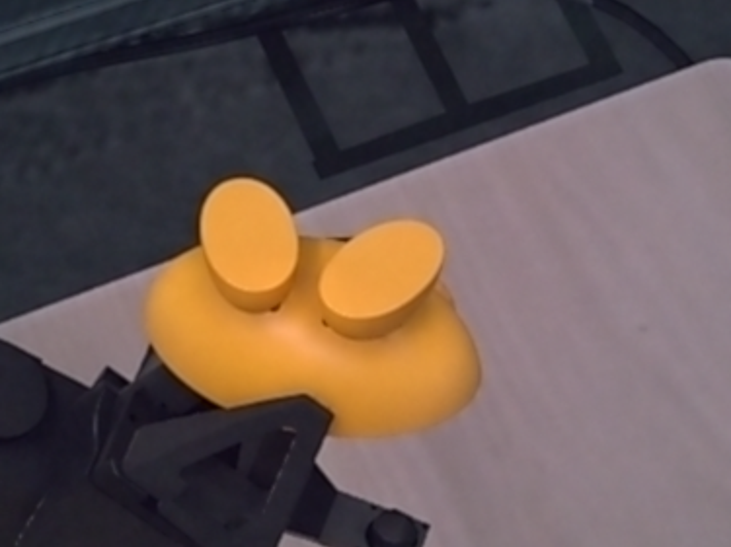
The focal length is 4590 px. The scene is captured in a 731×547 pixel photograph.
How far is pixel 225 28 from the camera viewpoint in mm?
2813

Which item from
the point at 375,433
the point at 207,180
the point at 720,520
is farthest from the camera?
the point at 207,180

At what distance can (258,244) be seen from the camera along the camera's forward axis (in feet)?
5.389

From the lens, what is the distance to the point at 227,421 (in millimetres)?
1656

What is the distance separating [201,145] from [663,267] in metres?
0.774

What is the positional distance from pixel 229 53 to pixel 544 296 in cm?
80.5

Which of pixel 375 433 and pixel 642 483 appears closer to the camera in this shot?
pixel 375 433

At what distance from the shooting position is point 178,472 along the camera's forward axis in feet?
5.476

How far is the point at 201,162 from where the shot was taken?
2781mm

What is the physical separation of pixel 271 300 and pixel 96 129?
1.165 metres

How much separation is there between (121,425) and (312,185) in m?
1.071

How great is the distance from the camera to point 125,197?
276.8 centimetres

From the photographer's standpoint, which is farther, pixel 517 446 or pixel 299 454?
pixel 517 446

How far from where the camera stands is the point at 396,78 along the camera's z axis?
2.813 meters

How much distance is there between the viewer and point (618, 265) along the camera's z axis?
80.78 inches

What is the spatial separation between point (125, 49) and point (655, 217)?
79.7cm

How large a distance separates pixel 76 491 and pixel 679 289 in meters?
0.409

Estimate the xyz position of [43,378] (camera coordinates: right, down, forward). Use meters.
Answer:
(-0.125, 0.041, 1.785)

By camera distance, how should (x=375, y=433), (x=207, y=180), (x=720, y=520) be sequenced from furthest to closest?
(x=207, y=180) → (x=720, y=520) → (x=375, y=433)

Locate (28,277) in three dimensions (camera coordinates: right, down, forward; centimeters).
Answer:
(-20.1, 0.2, 274.0)

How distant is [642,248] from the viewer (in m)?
2.056

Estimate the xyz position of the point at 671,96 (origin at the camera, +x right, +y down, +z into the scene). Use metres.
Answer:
(0.140, -0.081, 2.094)
